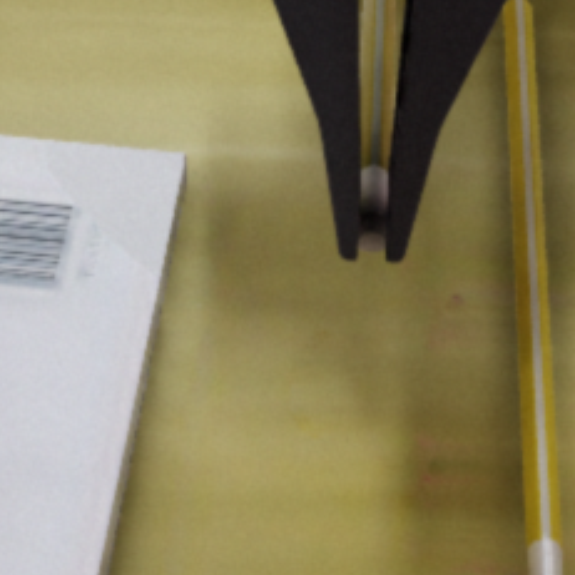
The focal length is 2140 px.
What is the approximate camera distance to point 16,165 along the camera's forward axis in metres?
0.508

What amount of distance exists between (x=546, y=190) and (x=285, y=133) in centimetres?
6.7

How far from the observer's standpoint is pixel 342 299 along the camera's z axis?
496mm

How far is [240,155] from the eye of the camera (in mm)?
527

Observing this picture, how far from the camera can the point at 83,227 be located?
0.495 meters

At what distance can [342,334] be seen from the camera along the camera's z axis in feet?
1.605

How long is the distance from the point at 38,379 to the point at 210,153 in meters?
0.089

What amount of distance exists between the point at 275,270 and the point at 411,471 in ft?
0.214

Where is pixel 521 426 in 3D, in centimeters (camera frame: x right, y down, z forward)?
(5.1, 3.0, 46.8)

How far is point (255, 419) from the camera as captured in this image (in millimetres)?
473

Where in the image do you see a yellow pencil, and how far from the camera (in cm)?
(518,85), 53.2 cm

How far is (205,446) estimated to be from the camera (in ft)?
1.537

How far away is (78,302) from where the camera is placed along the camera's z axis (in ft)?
1.574

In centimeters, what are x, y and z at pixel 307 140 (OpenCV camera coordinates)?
(0.5, -3.6, 53.0)
